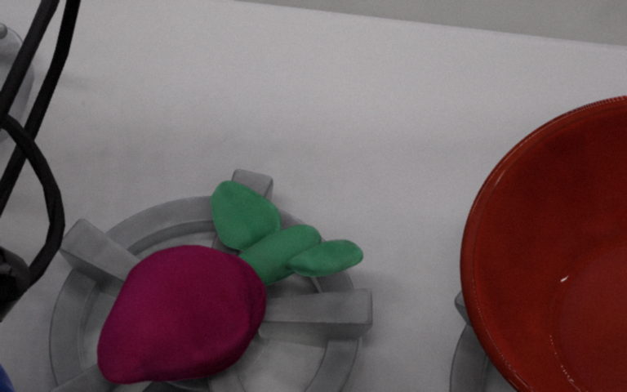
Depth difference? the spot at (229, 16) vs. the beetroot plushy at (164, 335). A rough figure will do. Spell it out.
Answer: fifteen centimetres
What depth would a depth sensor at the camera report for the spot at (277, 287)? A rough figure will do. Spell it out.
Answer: ninety-five centimetres
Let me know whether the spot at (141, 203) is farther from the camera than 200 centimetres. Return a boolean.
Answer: false
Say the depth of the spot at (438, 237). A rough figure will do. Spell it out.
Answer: ninety-six centimetres
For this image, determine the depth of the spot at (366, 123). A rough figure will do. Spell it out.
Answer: one hundred centimetres
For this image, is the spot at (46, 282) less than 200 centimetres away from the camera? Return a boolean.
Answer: true
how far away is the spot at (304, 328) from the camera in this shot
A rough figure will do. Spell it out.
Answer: ninety-two centimetres
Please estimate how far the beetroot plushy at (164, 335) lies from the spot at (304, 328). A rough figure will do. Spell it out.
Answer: seven centimetres
